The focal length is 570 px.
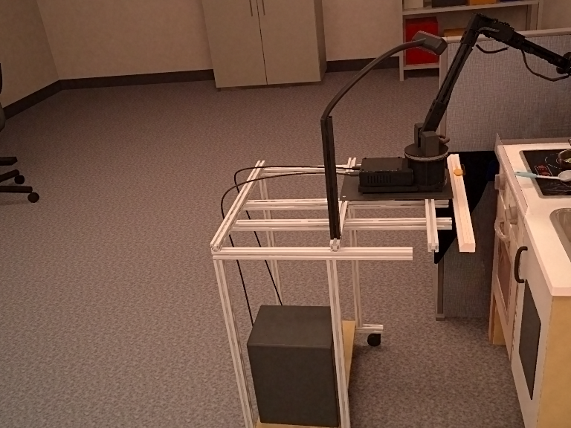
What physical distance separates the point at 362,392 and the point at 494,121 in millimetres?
853

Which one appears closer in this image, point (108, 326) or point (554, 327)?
point (554, 327)

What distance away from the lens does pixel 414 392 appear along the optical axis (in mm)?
1637

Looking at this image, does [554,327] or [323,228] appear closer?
[554,327]

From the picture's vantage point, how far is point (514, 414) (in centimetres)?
152.8

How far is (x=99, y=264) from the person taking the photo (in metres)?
2.489

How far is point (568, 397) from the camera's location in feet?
3.524

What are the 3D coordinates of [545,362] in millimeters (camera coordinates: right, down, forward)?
(476, 272, 1051)

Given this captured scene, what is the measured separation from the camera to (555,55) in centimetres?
121.7

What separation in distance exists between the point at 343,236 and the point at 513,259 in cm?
116.8

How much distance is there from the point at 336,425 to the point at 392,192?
601 mm

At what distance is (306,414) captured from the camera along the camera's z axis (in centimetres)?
143.6

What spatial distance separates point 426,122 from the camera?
4.180ft

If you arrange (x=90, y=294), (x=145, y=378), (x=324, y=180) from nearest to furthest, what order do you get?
(x=145, y=378)
(x=90, y=294)
(x=324, y=180)

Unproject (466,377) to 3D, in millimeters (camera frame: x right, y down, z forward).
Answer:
(527, 475, 1668)

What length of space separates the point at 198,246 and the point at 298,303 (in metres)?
0.657

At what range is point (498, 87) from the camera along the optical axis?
1.540m
